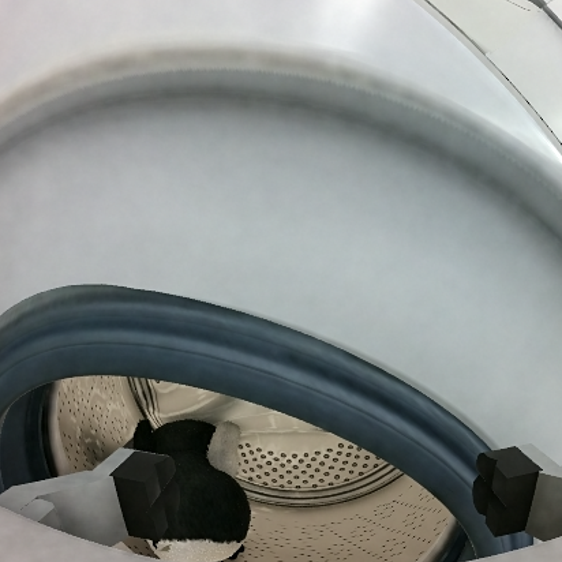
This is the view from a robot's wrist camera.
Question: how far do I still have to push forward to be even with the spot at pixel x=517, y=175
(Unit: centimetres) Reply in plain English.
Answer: The axial distance from the jaws to the spot at pixel x=517, y=175 is 0.9 cm.

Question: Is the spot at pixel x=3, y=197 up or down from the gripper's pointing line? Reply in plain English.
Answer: To aim directly at the spot at pixel x=3, y=197, the end effector must shift, in its own frame, up.

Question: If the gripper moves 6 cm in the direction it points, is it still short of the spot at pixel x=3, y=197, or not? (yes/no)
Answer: no

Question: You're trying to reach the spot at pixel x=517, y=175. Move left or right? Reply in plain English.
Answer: The spot at pixel x=517, y=175 is positioned to the gripper's right.

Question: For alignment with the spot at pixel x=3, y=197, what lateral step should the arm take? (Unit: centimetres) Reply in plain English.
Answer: The lateral shift required before the jaws line up with the spot at pixel x=3, y=197 is 12.8 cm left.

